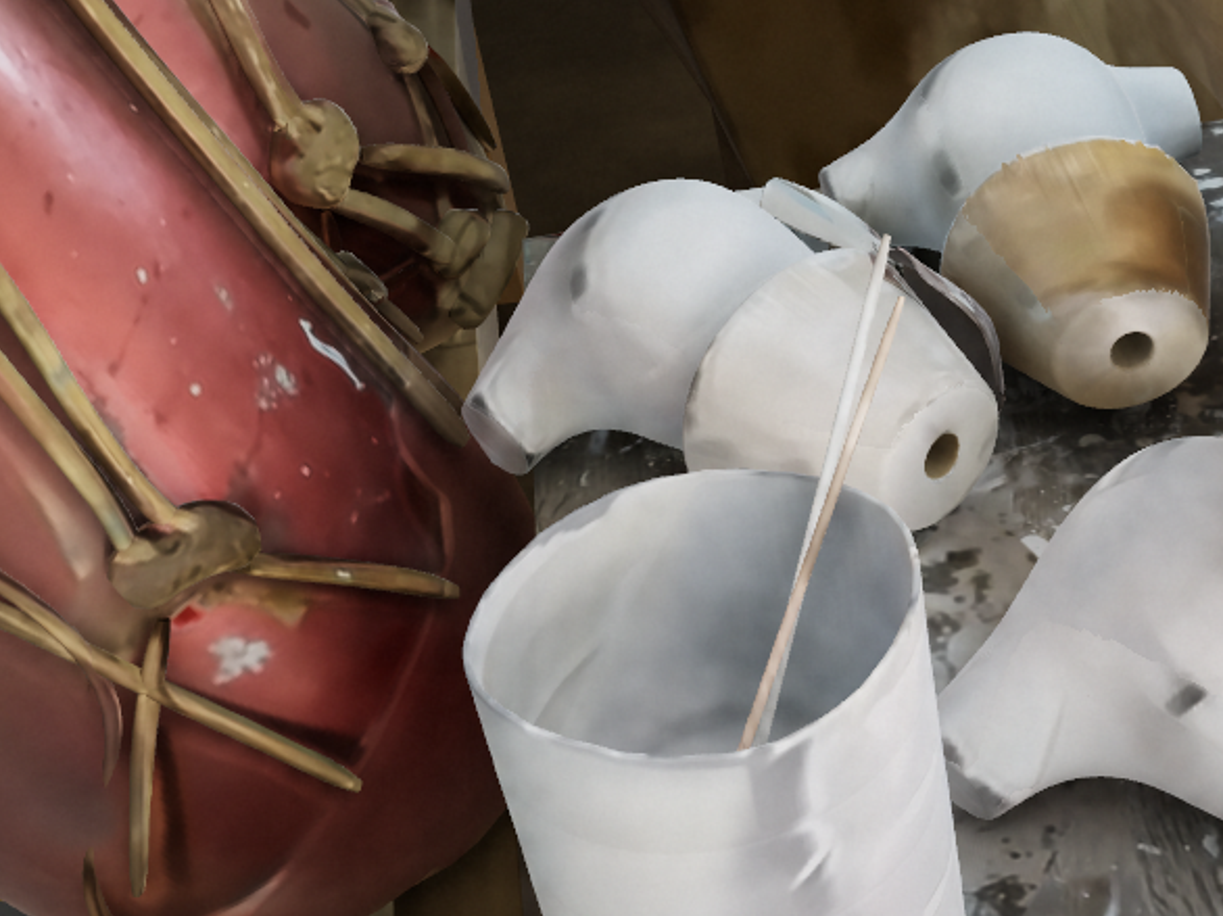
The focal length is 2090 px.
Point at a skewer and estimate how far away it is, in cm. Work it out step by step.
Location: (869, 311)
Edge pixels: (809, 546), (886, 236)
Size in pixels = sqrt((886 - 809)^2 + (546 - 236)^2) = 319 px
Physical size: about 7.1 cm
Depth = focal length * physical size / size in pixels = 2090 * 7.1 / 319 = 46.5 cm
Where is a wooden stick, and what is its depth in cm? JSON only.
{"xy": [754, 722], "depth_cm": 46.0}
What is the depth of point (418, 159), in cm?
91.9
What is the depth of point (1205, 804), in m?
0.521
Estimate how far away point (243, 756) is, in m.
0.681
